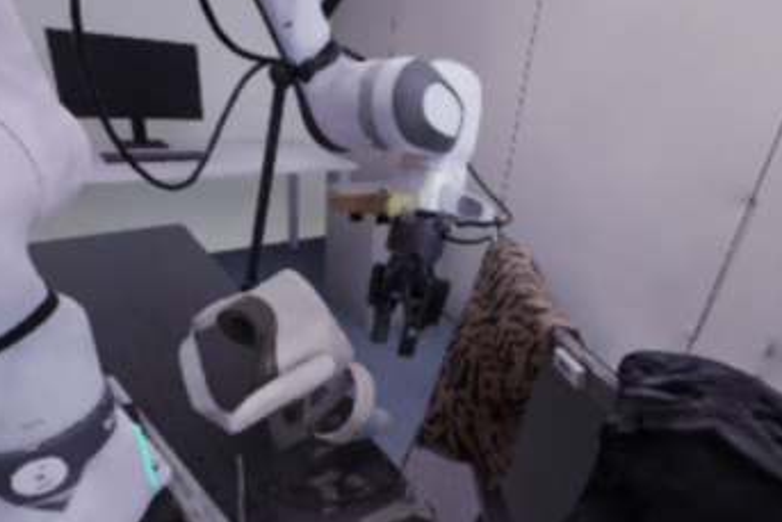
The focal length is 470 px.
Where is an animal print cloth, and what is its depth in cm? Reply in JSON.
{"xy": [486, 429], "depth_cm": 42.3}
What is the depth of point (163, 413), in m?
0.632
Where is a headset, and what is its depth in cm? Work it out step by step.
Position in the image: (288, 365)
Edges: (189, 396), (325, 306)
Span in pixels = sqrt((325 - 189)^2 + (396 - 306)^2) = 163 px
Real span ≈ 17.5 cm
Depth = focal length * real span / span in pixels = 470 * 17.5 / 163 = 50.5 cm
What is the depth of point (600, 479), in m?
0.233
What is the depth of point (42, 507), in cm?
38.2
